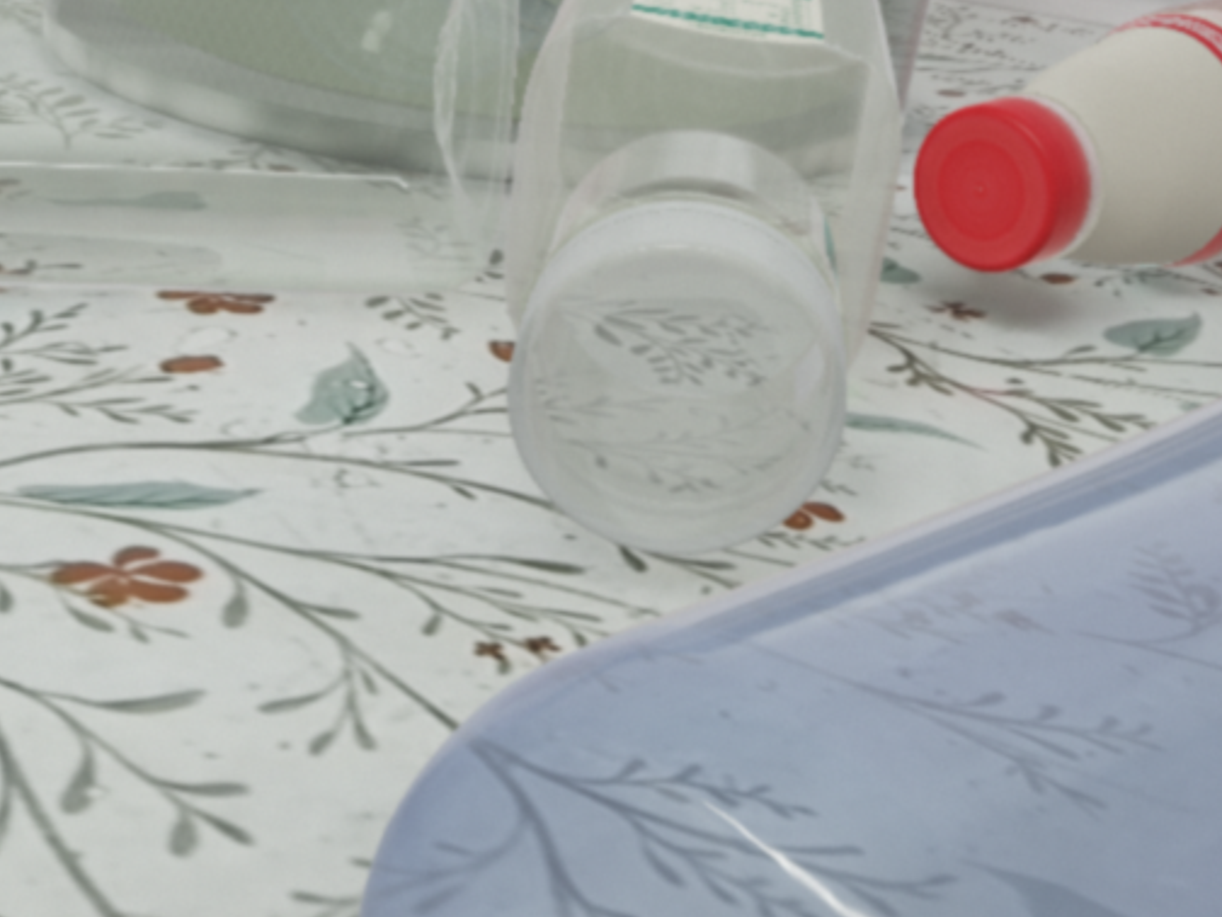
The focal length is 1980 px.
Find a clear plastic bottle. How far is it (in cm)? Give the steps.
Location: (655, 100)
Edges: (521, 117), (899, 167)
Size in the image = √((899 - 521)² + (167 - 117)²) = 381 px
Real size ≈ 5.6 cm
Distance = focal length × real size / size in the image = 1980 × 5.6 / 381 = 29.1 cm
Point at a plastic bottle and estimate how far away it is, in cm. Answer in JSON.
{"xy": [8, 15], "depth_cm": 28.3}
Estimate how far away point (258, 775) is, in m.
0.194
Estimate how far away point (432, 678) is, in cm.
21.6
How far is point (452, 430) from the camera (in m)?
0.281
